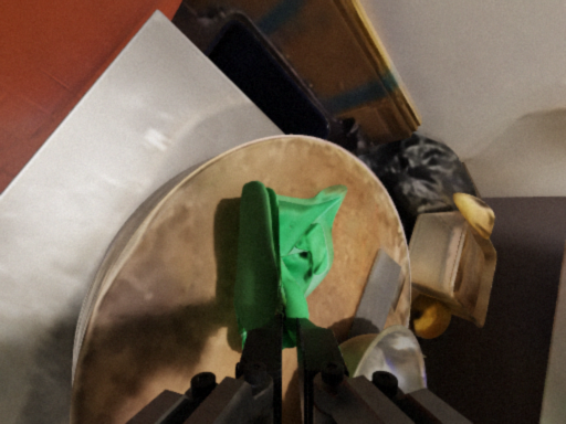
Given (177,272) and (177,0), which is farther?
(177,0)

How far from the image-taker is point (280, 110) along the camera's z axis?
663mm

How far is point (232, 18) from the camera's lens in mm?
542

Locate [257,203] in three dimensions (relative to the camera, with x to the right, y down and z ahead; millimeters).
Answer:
(-15, -5, 151)

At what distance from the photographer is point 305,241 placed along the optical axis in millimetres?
274

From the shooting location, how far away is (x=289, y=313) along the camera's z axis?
0.128 m

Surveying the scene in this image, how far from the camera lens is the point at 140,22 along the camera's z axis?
3.186 ft

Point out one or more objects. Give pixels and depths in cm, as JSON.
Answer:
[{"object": "green cloth", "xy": [289, 246], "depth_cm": 26.0}, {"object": "cleaver", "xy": [365, 316], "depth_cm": 34.9}]

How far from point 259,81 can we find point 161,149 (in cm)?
40.4

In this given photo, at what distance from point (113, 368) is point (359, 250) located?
0.275 m

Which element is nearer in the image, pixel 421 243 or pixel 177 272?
pixel 177 272

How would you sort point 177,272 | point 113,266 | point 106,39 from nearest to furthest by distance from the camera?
point 113,266, point 177,272, point 106,39

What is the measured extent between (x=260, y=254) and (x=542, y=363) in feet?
2.375

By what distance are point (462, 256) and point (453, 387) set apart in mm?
355

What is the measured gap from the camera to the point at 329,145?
0.306 meters

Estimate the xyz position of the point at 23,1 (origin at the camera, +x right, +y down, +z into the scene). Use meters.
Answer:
(-0.754, -0.612, 0.783)

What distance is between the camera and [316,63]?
21.98 inches

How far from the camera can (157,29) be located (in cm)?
27.2
